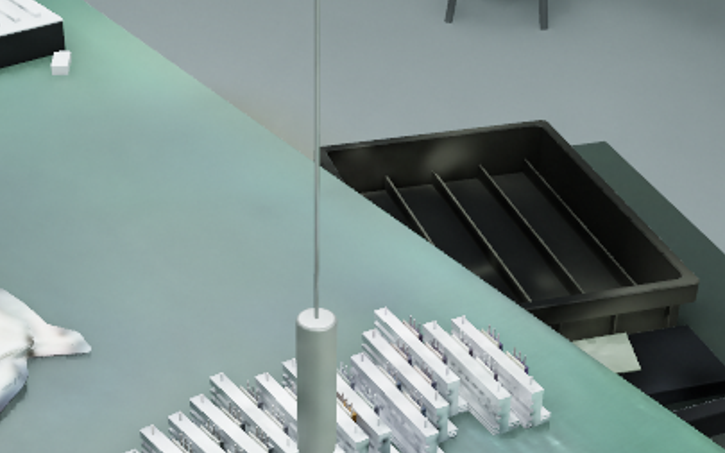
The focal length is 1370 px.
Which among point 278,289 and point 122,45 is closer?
point 278,289

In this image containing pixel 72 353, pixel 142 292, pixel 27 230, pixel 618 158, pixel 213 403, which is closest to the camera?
pixel 213 403

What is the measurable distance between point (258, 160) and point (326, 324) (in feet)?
2.88

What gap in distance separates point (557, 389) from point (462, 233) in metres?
1.20

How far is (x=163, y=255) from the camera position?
1.05 metres

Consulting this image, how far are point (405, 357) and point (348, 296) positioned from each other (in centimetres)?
12.9

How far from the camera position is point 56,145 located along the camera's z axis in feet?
3.96

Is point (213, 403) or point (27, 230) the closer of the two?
point (213, 403)

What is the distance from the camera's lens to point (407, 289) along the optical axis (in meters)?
1.02

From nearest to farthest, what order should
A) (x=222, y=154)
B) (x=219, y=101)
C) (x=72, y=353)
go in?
(x=72, y=353), (x=222, y=154), (x=219, y=101)

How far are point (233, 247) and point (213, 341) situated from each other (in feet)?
0.42

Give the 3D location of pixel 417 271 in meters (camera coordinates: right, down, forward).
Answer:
(0.042, 0.034, 1.038)

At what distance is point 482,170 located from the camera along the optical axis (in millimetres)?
2242

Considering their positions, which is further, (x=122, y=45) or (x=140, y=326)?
(x=122, y=45)

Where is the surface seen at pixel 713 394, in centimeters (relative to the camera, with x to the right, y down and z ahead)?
(45.0, 21.6, 177.0)

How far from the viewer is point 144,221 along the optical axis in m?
1.09

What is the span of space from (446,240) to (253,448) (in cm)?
130.2

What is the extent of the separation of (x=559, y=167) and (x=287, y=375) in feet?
4.54

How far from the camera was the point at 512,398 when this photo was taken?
883 mm

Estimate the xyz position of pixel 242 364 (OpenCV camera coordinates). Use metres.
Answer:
(-0.082, 0.094, 0.929)

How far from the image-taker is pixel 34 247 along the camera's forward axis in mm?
1056

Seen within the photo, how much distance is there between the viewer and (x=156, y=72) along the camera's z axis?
1.35 m

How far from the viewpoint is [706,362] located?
5.890ft
